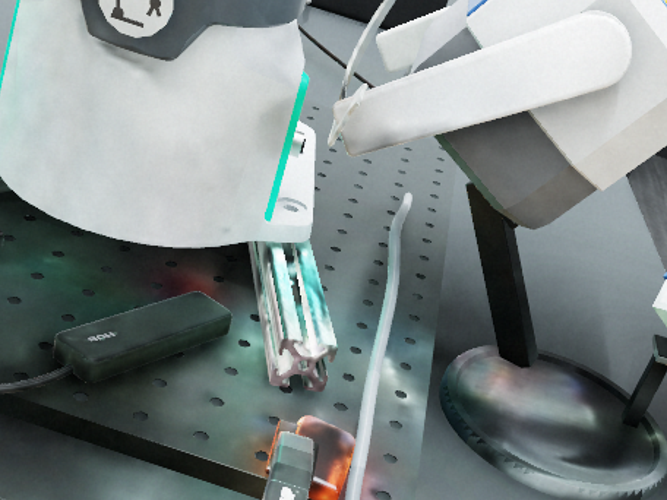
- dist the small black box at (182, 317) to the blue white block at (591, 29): 0.210 m
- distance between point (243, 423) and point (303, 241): 0.129 m
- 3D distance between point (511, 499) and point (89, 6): 0.279 m
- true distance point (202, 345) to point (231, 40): 0.137 m
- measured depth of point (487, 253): 0.535 m
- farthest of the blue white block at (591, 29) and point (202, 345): point (202, 345)
